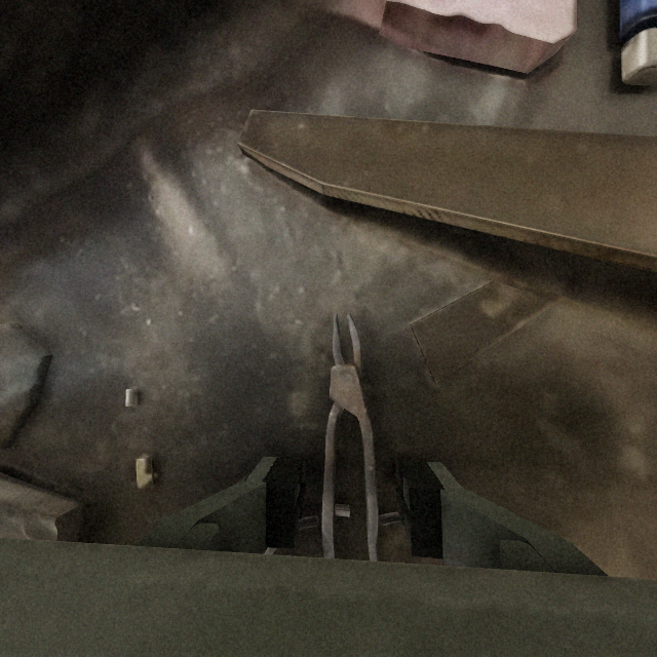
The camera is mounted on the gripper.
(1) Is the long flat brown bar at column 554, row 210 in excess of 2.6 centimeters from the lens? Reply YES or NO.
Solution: YES
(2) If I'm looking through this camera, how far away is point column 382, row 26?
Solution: 8.4 centimeters
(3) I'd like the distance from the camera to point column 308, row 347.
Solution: 9.0 centimeters
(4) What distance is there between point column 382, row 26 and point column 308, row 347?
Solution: 12.4 centimeters
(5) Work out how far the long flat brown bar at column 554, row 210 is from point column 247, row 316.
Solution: 10.2 centimeters
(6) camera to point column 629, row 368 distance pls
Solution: 8.3 centimeters
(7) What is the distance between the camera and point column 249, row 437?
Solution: 9.0 centimeters
